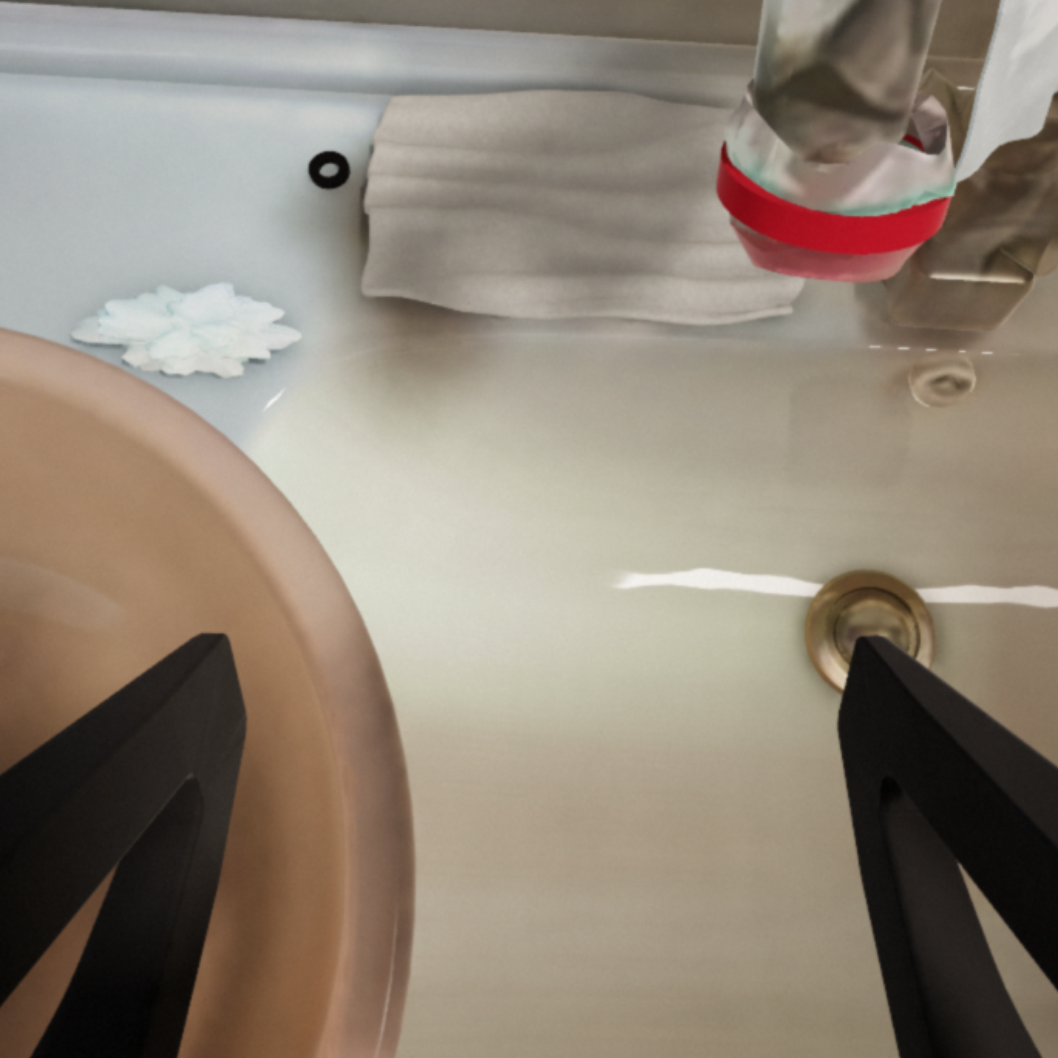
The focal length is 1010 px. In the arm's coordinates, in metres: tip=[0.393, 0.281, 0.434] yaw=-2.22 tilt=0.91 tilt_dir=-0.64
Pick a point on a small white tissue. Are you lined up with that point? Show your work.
Small white tissue: pixel (217, 322)
Going straight down, the gripper lands at: (549, 782)
Offset right in the picture ≈ -0.121 m
Offset up in the picture ≈ 0.155 m
Picture right, in the arm's axes = (cos(yaw), sin(yaw)) = (cos(-2.22), sin(-2.22)) = (-0.605, -0.797)
Picture up, in the arm's axes = (-sin(yaw), cos(yaw)) = (0.797, -0.605)
Move = offset right × picture right + offset up × picture up = -0.121 × (-0.605, -0.797) + 0.155 × (0.797, -0.605) = (0.197, 0.003) m
New position = tip + move = (0.393, 0.281) + (0.197, 0.003) = (0.590, 0.284) m
Distance to move = √(0.197² + 0.003²) = 0.197 m
Lined up (within 0.02 m)? 0.197 ≥ 0.02, so no
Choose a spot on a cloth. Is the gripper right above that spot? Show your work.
Cloth: pixel (596, 169)
Going straight down, the gripper lands at: (549, 782)
Offset right in the picture ≈ 0.015 m
Offset up in the picture ≈ 0.226 m
Picture right, in the arm's axes = (cos(yaw), sin(yaw)) = (cos(-2.22), sin(-2.22)) = (-0.605, -0.797)
Picture up, in the arm's axes = (-sin(yaw), cos(yaw)) = (0.797, -0.605)
Move = offset right × picture right + offset up × picture up = 0.015 × (-0.605, -0.797) + 0.226 × (0.797, -0.605) = (0.171, -0.149) m
New position = tip + move = (0.393, 0.281) + (0.171, -0.149) = (0.564, 0.132) m
Distance to move = √(0.171² + (-0.149)²) = 0.227 m
Lined up (within 0.02 m)? 0.227 ≥ 0.02, so no
